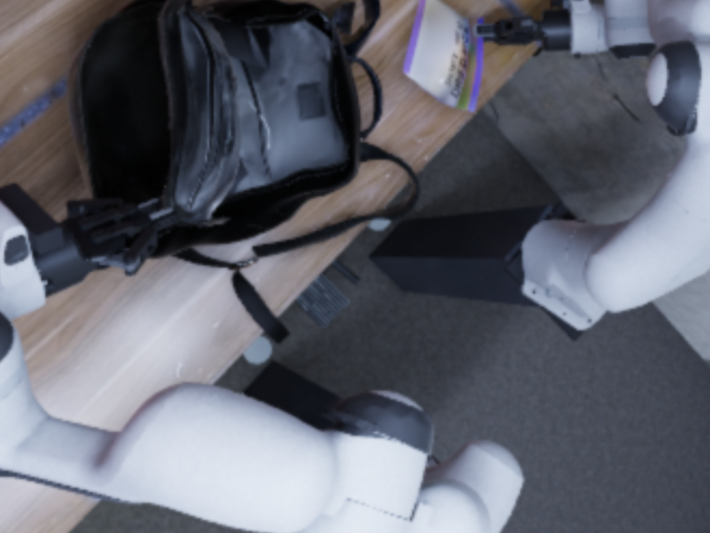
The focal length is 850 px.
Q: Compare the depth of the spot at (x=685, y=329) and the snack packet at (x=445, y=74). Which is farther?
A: the spot at (x=685, y=329)
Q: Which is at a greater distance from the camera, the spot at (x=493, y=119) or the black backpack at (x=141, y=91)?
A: the spot at (x=493, y=119)
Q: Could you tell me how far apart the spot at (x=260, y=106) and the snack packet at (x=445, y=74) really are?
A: 0.32 m
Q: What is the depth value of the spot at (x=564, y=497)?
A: 2.57 m
